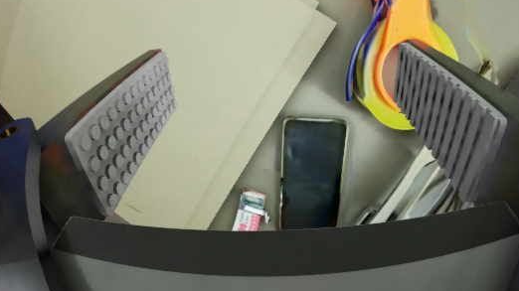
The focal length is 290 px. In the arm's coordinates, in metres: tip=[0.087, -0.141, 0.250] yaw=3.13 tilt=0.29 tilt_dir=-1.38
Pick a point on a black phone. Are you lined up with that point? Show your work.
Black phone: at (327, 141)
Going straight down, the gripper lands at: (297, 56)
Error right in the image ≈ 0.033 m
Error up in the image ≈ -0.100 m
Image right, in the arm's axes = (cos(yaw), sin(yaw)) = (cos(3.13), sin(3.13)) = (-1.000, 0.012)
Image up, in the arm's axes = (-sin(yaw), cos(yaw)) = (-0.012, -1.000)
Move = error right · image right + error up · image up = 0.033 · (-1.000, 0.012) + (-0.100) · (-0.012, -1.000) = (-0.032, 0.100) m
Target = tip + move = (0.087, -0.141) + (-0.032, 0.100) = (0.055, -0.041) m
Distance to move = √((-0.032)² + 0.100²) = 0.105 m
Lined up (within 0.02 m)? 0.105 ≥ 0.02, so no
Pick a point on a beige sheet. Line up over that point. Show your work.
Beige sheet: at (235, 154)
Going straight down, the gripper lands at: (297, 56)
Error right in the image ≈ -0.079 m
Error up in the image ≈ -0.115 m
Image right, in the arm's axes = (cos(yaw), sin(yaw)) = (cos(3.13), sin(3.13)) = (-1.000, 0.012)
Image up, in the arm's axes = (-sin(yaw), cos(yaw)) = (-0.012, -1.000)
Move = error right · image right + error up · image up = -0.079 · (-1.000, 0.012) + (-0.115) · (-0.012, -1.000) = (0.080, 0.114) m
Target = tip + move = (0.087, -0.141) + (0.080, 0.114) = (0.167, -0.027) m
Distance to move = √(0.080² + 0.114²) = 0.139 m
Lined up to begin with (within 0.02 m)? 0.139 ≥ 0.02, so no
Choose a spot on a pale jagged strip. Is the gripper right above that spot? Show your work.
Pale jagged strip: at (382, 213)
Going straight down, the gripper lands at: (297, 56)
Error right in the image ≈ 0.096 m
Error up in the image ≈ -0.181 m
Image right, in the arm's axes = (cos(yaw), sin(yaw)) = (cos(3.13), sin(3.13)) = (-1.000, 0.012)
Image up, in the arm's axes = (-sin(yaw), cos(yaw)) = (-0.012, -1.000)
Move = error right · image right + error up · image up = 0.096 · (-1.000, 0.012) + (-0.181) · (-0.012, -1.000) = (-0.094, 0.182) m
Target = tip + move = (0.087, -0.141) + (-0.094, 0.182) = (-0.007, 0.041) m
Distance to move = √((-0.094)² + 0.182²) = 0.205 m
Lined up (within 0.02 m)? 0.205 ≥ 0.02, so no
